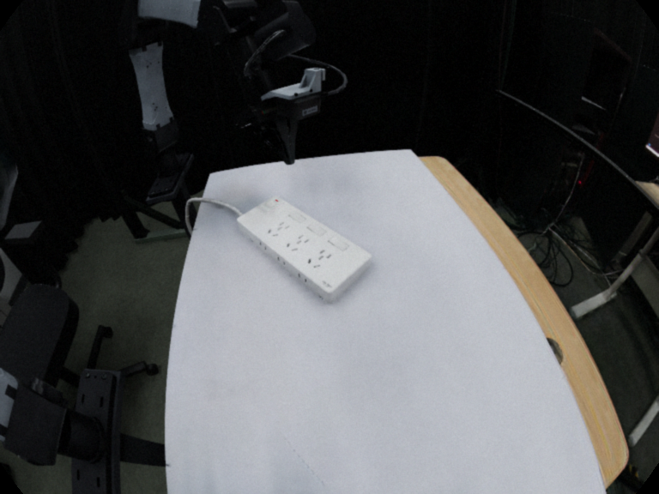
The range from the camera to the white power strip at [290, 248] is 38.0 cm.
Measured from the camera, the white power cord at [238, 212] is 45.6 cm away.
The spot at pixel [263, 237] lies at roughly 39.6 cm from the camera.
The depth of the spot at pixel [250, 48] is 28.7 cm.
